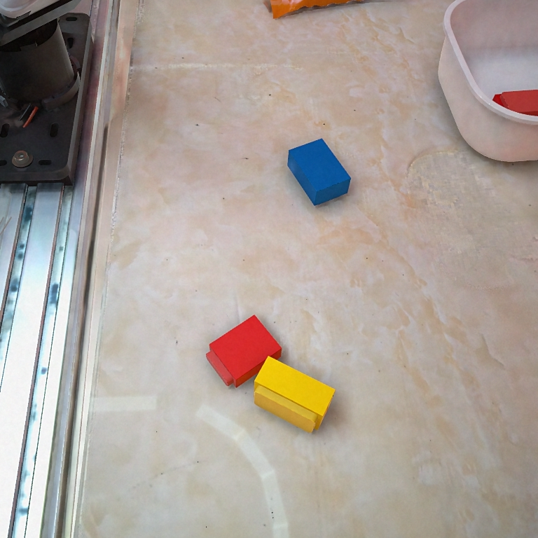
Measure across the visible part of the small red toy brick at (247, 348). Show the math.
True size ≈ 4.5 cm
Opposite edges: (215, 371), (269, 333)
Apparent size = sqrt((269 - 215)^2 + (371 - 333)^2) = 66 px
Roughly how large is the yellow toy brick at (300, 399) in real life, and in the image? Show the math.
True size ≈ 4.8 cm
Opposite edges: (255, 377), (325, 412)
Apparent size = sqrt((325 - 255)^2 + (412 - 377)^2) = 78 px
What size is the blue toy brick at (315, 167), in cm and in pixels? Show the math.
True size ≈ 5.2 cm
Opposite edges: (301, 145), (336, 197)
Apparent size = sqrt((336 - 301)^2 + (197 - 145)^2) = 63 px
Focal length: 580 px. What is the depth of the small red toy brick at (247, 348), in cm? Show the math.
Depth = focal length * true size / apparent size = 580 * 4.5 / 66 = 39.5 cm
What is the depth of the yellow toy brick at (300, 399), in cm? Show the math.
Depth = focal length * true size / apparent size = 580 * 4.8 / 78 = 35.7 cm
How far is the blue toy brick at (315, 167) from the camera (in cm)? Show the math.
Depth = focal length * true size / apparent size = 580 * 5.2 / 63 = 47.9 cm
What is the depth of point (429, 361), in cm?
40.9
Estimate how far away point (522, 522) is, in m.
0.36
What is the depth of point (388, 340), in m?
0.42
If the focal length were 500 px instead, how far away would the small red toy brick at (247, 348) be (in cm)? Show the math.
Depth = focal length * true size / apparent size = 500 * 4.5 / 66 = 34.1 cm
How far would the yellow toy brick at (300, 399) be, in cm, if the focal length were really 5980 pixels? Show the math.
Depth = focal length * true size / apparent size = 5980 * 4.8 / 78 = 368.0 cm
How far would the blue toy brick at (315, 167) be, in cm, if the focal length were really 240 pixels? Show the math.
Depth = focal length * true size / apparent size = 240 * 5.2 / 63 = 19.8 cm
